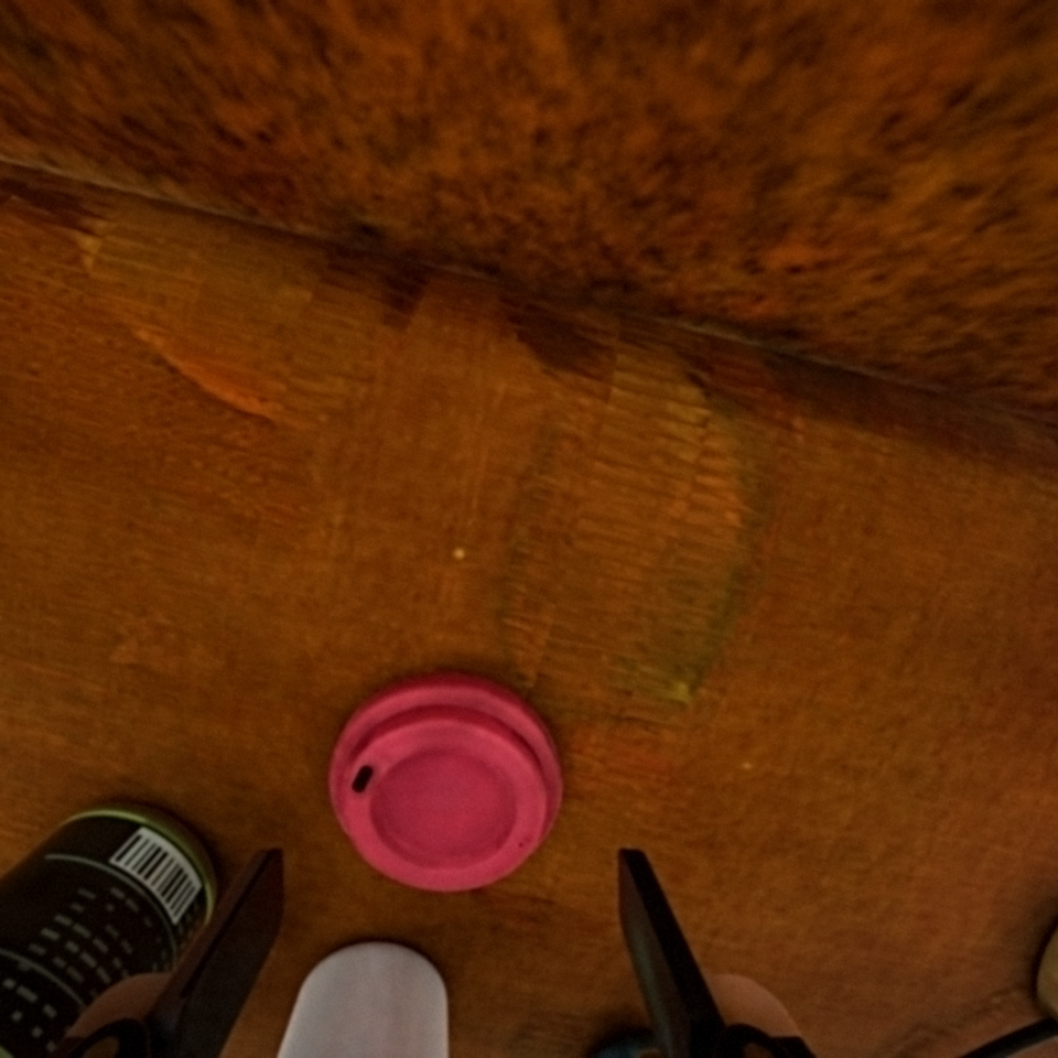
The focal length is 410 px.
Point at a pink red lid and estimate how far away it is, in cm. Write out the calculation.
Location: (451, 789)
Endpoints: (366, 701), (524, 859)
Size in the image = √((524 − 366)² + (859 − 701)²) = 223 px
True size ≈ 8.8 cm
Distance = focal length × true size / size in the image = 410 × 8.8 / 223 = 16.2 cm
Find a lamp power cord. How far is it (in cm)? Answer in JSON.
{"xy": [1046, 1034], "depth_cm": 19.7}
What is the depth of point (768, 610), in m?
0.170
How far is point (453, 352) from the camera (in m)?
0.161
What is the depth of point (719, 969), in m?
0.208
